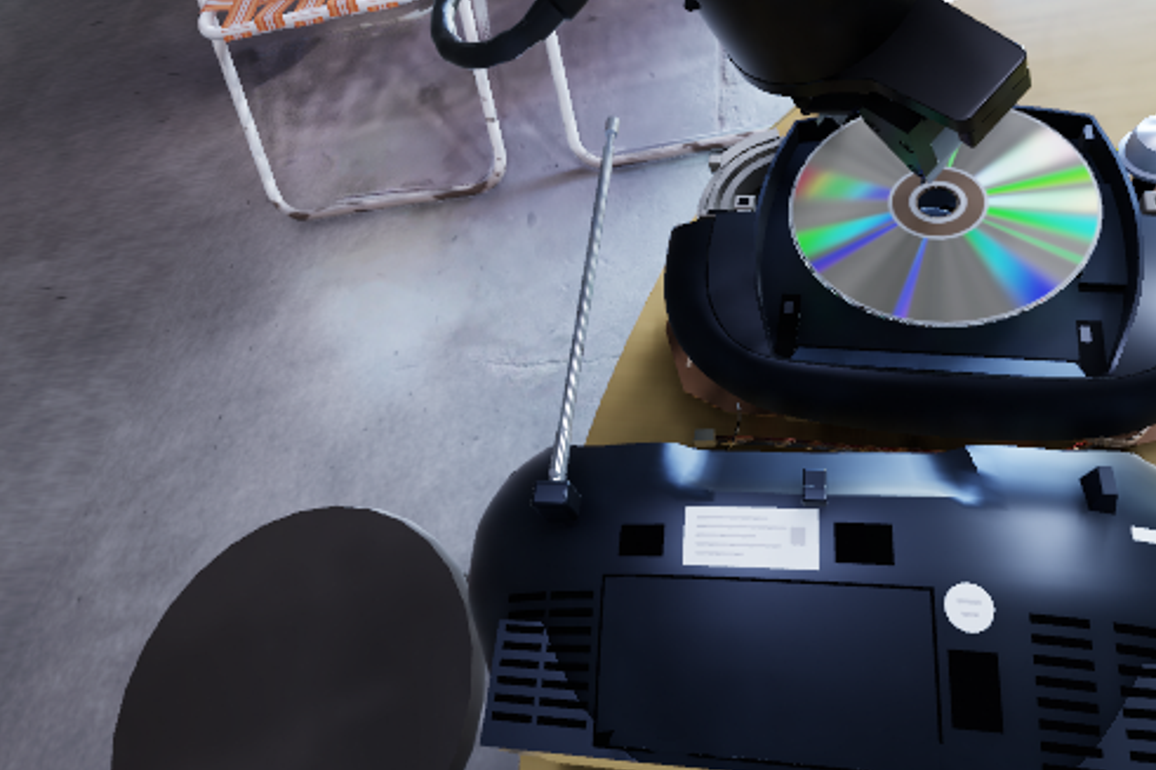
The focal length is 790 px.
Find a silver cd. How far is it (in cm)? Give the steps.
Position in the image: (926, 274)
Opposite edges: (791, 227), (1101, 212)
Size in pixels = √((1101 - 791)² + (227 - 212)²) = 310 px
Real size ≈ 11.8 cm
Distance from the camera = focal length · real size / size in pixels = 790 · 11.8 / 310 = 30.1 cm
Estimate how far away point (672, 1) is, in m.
1.768
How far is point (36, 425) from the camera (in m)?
1.516
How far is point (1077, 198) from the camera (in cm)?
31.0
